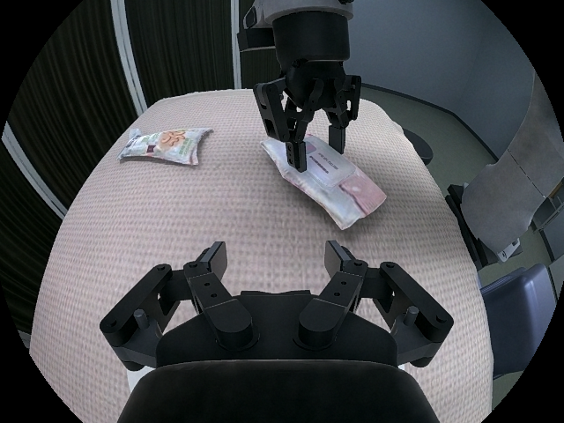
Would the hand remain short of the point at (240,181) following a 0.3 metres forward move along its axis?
No

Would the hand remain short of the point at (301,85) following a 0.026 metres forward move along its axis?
Yes

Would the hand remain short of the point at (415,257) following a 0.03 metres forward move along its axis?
Yes

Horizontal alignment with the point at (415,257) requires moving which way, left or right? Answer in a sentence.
Compared with the jaws, the point at (415,257) is off to the right.

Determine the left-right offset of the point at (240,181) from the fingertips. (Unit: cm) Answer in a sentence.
I need to move sideways to line up with the point at (240,181), and the move is 5.0 centimetres to the left.

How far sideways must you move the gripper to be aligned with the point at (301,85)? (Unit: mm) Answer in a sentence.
Centering the tool tip on the point at (301,85) calls for a sideways translation of 25 millimetres to the right.

